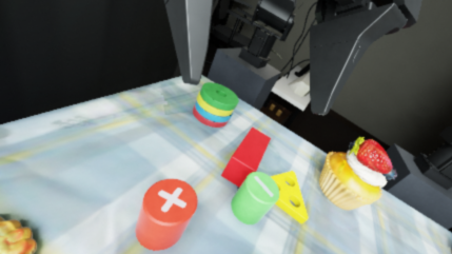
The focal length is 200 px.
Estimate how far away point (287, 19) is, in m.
0.41
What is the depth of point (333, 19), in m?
0.15
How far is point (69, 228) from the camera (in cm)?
10.2
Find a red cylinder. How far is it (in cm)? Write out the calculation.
Pixel: (166, 203)
Edges: (142, 203), (187, 225)
Apparent size = √((187 - 142)² + (225 - 203)²) = 50 px
Real size ≈ 2.7 cm
Depth = focal length · real size / apparent size = 200 · 2.7 / 50 = 10.8 cm
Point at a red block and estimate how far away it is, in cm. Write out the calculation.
Pixel: (249, 157)
Edges: (235, 150), (259, 165)
Apparent size = √((259 - 235)² + (165 - 150)²) = 28 px
Real size ≈ 2.4 cm
Depth = focal length · real size / apparent size = 200 · 2.4 / 28 = 17.1 cm
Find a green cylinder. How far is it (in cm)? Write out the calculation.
Pixel: (250, 193)
Edges: (236, 218), (271, 178)
Apparent size = √((271 - 236)² + (218 - 178)²) = 53 px
Real size ≈ 3.9 cm
Depth = focal length · real size / apparent size = 200 · 3.9 / 53 = 14.7 cm
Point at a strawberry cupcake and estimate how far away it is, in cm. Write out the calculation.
Pixel: (356, 188)
Edges: (322, 191), (389, 158)
Apparent size = √((389 - 322)² + (191 - 158)²) = 75 px
Real size ≈ 7.4 cm
Depth = focal length · real size / apparent size = 200 · 7.4 / 75 = 19.7 cm
